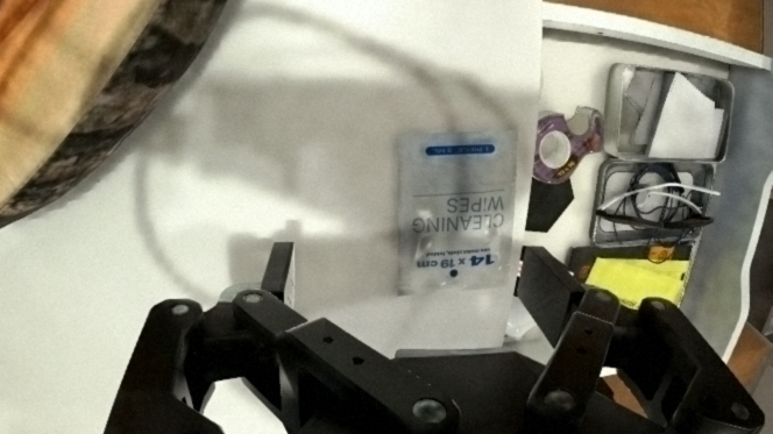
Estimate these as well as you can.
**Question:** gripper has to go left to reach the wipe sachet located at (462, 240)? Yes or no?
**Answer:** No.

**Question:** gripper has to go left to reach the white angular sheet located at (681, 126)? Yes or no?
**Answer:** No.

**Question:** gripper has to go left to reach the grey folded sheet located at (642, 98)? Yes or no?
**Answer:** No.

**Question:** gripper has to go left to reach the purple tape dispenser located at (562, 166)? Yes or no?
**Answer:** No.

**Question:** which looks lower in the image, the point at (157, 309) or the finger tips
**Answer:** The point at (157, 309).

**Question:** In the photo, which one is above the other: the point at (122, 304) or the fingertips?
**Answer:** The fingertips.

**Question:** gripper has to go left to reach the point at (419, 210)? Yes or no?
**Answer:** No.

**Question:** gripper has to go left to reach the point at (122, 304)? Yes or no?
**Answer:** Yes.

